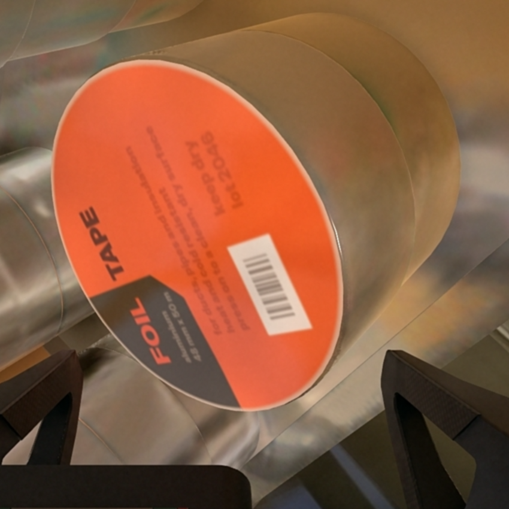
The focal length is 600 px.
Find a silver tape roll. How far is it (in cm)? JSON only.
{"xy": [215, 185], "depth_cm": 17.9}
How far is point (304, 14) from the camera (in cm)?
24.2
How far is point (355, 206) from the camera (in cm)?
16.8
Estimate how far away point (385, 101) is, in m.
0.197
